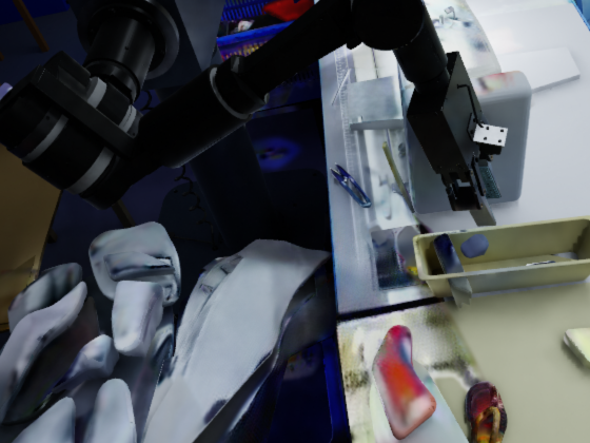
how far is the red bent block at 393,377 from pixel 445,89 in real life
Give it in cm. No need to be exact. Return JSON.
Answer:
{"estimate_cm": 36}
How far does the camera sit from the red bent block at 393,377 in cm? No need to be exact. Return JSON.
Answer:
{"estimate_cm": 80}
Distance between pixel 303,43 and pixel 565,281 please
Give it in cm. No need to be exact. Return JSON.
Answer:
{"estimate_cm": 53}
